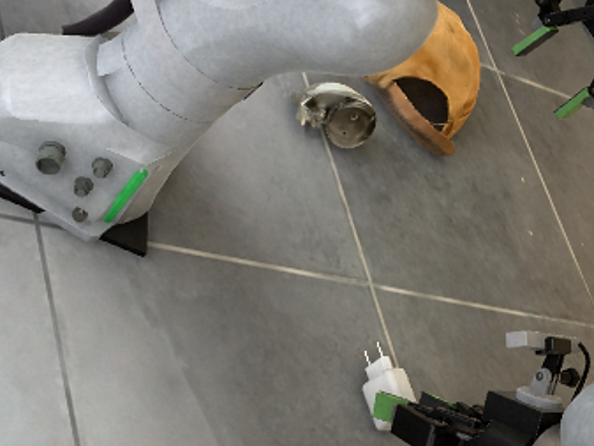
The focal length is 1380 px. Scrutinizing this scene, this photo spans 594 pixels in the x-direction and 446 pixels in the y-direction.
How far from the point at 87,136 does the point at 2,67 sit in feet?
0.307

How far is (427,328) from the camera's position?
4.768ft

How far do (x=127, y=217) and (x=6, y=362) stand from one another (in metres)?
0.209

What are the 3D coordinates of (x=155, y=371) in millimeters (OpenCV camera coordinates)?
(-119, 125, 1164)

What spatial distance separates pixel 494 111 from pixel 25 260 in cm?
85.7

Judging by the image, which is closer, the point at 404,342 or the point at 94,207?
the point at 94,207

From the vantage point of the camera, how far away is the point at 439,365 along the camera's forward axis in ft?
4.696

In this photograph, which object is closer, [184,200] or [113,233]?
[113,233]

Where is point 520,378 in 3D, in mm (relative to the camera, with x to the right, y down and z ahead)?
(245, 170, 1516)

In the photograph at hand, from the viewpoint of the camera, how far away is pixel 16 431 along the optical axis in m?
1.037

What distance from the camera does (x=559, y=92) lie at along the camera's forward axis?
6.509 ft

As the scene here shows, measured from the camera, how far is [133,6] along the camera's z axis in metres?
1.132

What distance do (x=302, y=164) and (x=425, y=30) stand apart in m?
0.469

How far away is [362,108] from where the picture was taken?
59.51 inches

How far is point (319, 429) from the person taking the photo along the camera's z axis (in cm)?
125.8

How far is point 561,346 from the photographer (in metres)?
1.171

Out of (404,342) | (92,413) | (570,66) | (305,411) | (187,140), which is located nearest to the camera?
(92,413)
